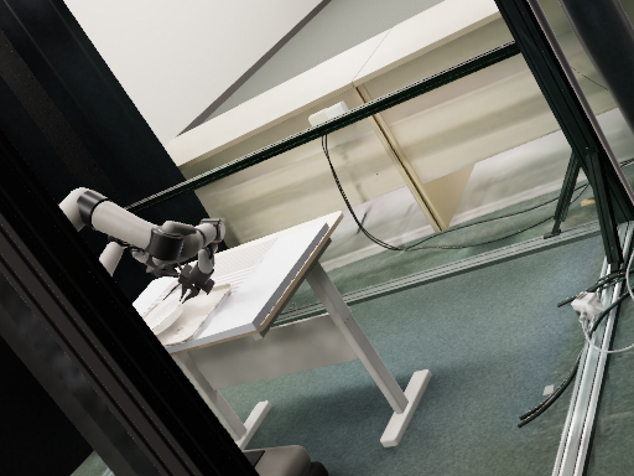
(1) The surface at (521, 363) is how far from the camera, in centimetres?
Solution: around 284 cm
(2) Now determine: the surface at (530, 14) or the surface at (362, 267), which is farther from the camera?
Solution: the surface at (362, 267)
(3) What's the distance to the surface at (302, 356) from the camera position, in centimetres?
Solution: around 302 cm
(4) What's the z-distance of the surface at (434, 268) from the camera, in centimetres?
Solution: around 369 cm
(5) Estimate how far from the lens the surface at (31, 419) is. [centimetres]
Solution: around 389 cm
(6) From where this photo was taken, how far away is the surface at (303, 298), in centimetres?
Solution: around 422 cm
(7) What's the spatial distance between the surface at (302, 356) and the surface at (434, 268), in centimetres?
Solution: around 88 cm
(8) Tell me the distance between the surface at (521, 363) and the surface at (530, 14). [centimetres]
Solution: around 107 cm
